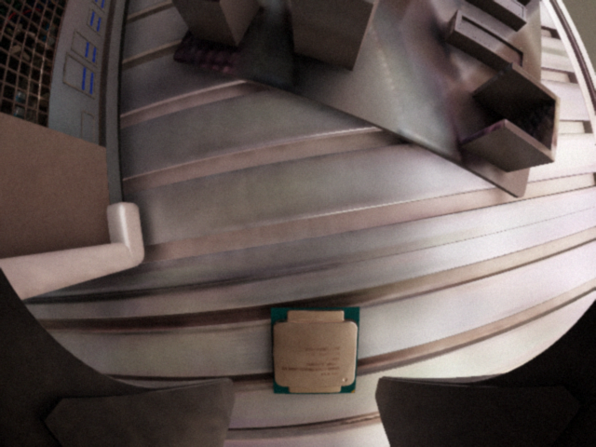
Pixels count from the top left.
[INFO] depth of pixel (83, 123) (centimeters): 11.3
[INFO] depth to pixel (119, 193) (centimeters): 14.0
[INFO] estimated depth of the cpu at (318, 353) (centimeters): 14.2
[INFO] distance camera to pixel (281, 341) (centimeters): 14.2
[INFO] pixel (63, 139) depth value (centimeters): 9.6
